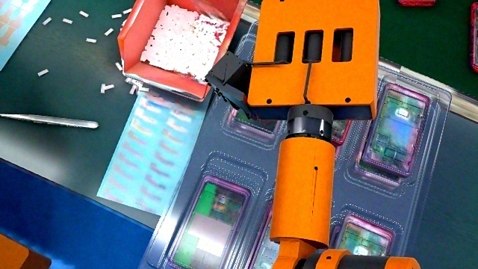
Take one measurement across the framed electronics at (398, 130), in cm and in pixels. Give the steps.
Real span: about 6.4 cm
Edges: (372, 122), (420, 137)
Span in the image = sqrt((420 - 372)^2 + (137 - 122)^2) = 50 px
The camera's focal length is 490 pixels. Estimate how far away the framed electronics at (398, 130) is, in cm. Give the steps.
Distance from the camera = focal length * real span / span in the image = 490 * 6.4 / 50 = 62.7 cm
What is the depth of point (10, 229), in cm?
128.8
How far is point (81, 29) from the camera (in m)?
0.717
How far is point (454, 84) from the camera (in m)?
0.731
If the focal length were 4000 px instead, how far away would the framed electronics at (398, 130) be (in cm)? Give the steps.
Distance from the camera = focal length * real span / span in the image = 4000 * 6.4 / 50 = 512.0 cm
